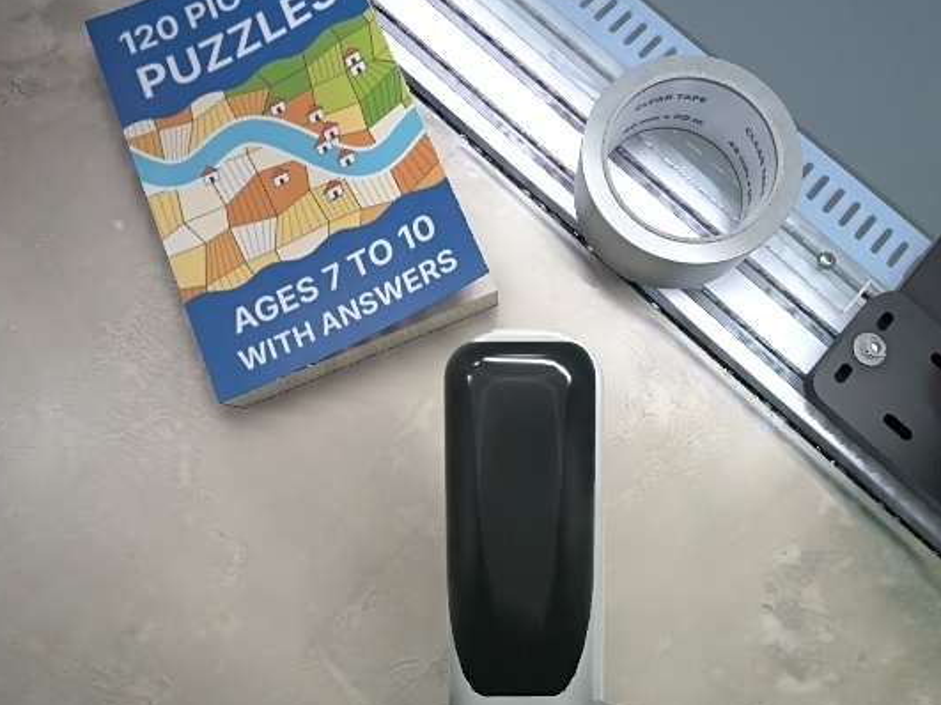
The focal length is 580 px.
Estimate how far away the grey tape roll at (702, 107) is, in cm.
26.4
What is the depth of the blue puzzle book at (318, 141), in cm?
25.6
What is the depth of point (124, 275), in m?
0.274
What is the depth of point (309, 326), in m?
0.245
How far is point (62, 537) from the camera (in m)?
0.250
